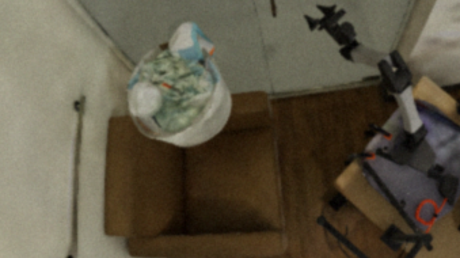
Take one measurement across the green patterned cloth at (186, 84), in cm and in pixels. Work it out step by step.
Physical size ≈ 21.8 cm
Endpoints: (161, 94), (211, 76)
Apparent size = √((211 − 161)² + (94 − 76)²) = 53 px
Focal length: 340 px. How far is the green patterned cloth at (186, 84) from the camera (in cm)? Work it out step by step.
Distance = focal length × physical size / apparent size = 340 × 21.8 / 53 = 139.8 cm
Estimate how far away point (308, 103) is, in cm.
230.2
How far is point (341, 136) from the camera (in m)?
2.165
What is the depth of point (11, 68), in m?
0.912
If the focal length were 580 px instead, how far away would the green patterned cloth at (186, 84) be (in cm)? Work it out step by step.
Distance = focal length × physical size / apparent size = 580 × 21.8 / 53 = 238.6 cm
